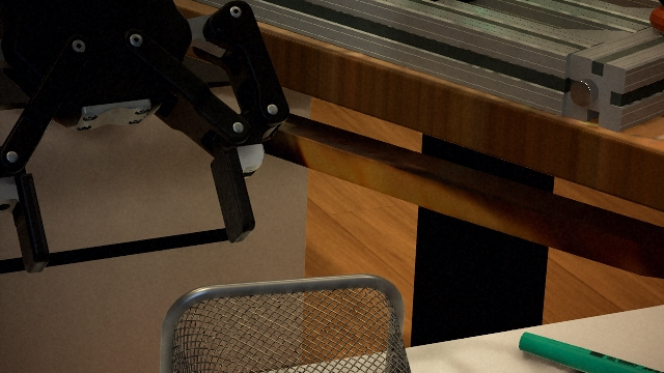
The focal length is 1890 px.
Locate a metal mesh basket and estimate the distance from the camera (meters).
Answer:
(339, 282), 0.768 meters

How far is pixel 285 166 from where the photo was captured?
2259mm

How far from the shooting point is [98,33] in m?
0.81

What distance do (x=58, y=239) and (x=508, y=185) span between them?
104.0 centimetres

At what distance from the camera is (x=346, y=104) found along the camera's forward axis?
1247 mm

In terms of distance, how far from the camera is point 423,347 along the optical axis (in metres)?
0.94

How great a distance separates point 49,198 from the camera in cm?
213.6

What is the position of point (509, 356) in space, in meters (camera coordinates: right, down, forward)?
(0.088, 0.084, 0.933)

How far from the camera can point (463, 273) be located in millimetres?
1444

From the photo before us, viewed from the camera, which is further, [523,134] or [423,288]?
[423,288]

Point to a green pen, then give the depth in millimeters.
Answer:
[541,343], 926 millimeters

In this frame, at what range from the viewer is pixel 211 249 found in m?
2.25

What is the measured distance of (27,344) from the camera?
218.8 cm

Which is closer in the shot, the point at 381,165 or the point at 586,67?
the point at 586,67

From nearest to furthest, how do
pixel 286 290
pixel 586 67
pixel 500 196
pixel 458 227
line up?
pixel 286 290 < pixel 586 67 < pixel 500 196 < pixel 458 227

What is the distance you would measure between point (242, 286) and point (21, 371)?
4.873 feet

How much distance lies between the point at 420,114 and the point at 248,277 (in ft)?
3.63

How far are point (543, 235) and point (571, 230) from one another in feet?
0.07

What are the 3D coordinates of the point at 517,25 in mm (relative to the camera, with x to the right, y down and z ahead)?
(115, -101, 1177)
